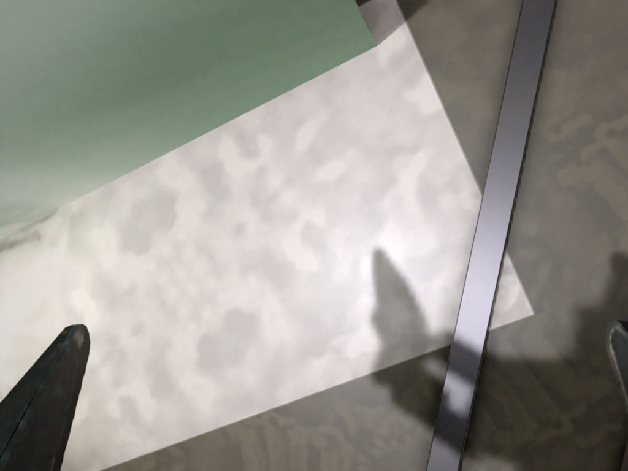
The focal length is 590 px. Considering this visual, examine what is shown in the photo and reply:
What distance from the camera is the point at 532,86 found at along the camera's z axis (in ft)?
0.814

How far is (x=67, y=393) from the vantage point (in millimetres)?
104

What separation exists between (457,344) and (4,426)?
0.656 ft

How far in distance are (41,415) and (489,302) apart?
0.646 ft

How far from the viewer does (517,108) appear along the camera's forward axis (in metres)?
0.250

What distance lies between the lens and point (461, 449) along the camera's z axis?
253 mm

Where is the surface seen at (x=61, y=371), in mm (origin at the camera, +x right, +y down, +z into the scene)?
(-43, 23, 101)

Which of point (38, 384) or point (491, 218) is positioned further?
point (491, 218)

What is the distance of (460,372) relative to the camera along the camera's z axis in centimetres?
25.4

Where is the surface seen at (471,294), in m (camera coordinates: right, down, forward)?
(0.068, 0.026, 0.254)

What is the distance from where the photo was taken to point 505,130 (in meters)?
0.251

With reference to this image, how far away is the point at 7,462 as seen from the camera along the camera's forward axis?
0.083m

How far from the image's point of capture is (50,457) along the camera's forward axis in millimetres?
97

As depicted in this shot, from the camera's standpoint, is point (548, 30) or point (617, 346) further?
point (548, 30)

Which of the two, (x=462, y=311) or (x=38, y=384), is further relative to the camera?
(x=462, y=311)

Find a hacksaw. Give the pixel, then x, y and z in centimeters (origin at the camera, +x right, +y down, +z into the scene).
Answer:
(494, 218), at (7.7, -0.7, 25.1)

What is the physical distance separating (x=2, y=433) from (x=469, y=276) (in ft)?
0.664
